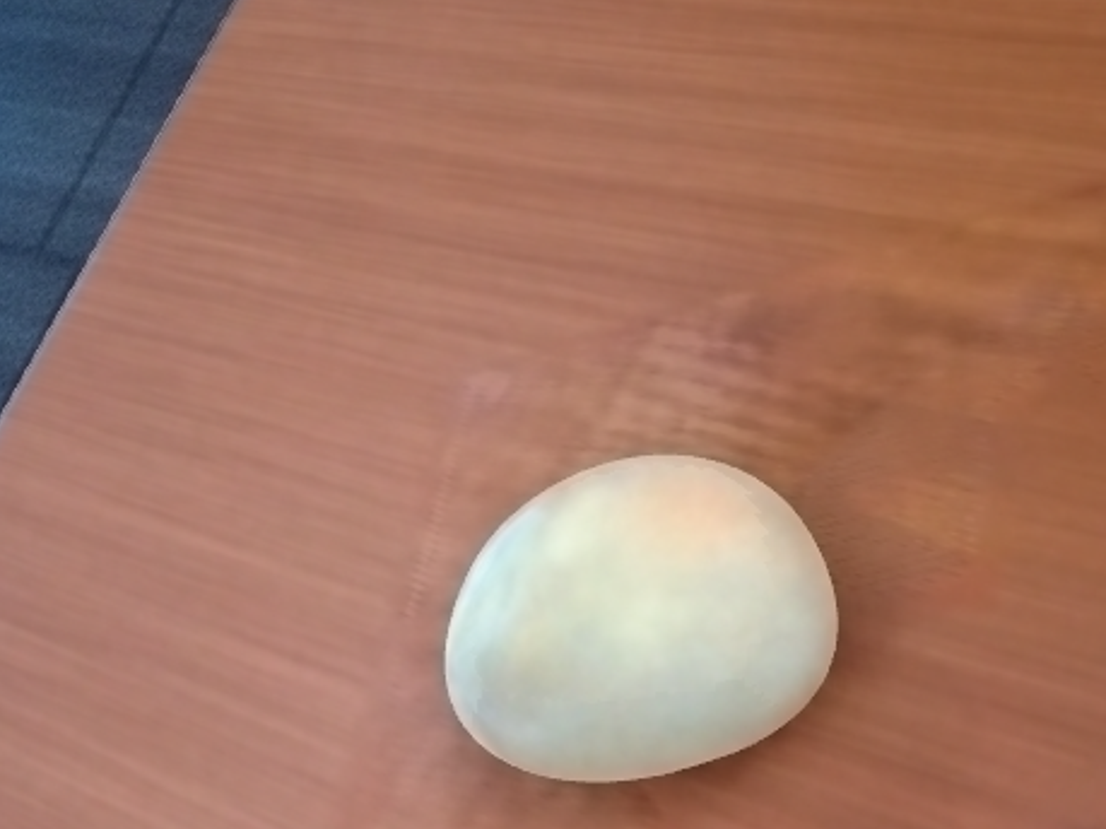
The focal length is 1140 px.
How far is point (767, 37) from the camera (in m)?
0.203
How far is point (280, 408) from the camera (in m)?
0.210
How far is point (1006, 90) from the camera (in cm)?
18.4
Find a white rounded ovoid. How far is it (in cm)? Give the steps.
Position in the image: (637, 598)
Edges: (445, 682), (821, 557)
Size in pixels = sqrt((821 - 445)**2 + (682 - 557)**2) = 396 px
True size ~ 5.1 cm
Distance = focal length * true size / size in pixels = 1140 * 5.1 / 396 = 14.7 cm
